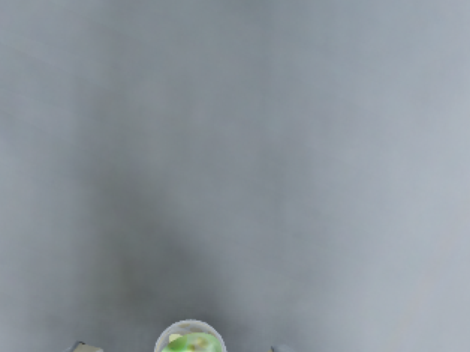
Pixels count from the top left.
The lateral correction needed for pixel (3, 12) is to the left.
To be level with pixel (3, 12), the gripper must still advance 3.1cm.
To line the gripper up with pixel (123, 38), it needs to move 1.0cm to the left.
The axial distance from the jaws to pixel (123, 38) is 2.9cm.
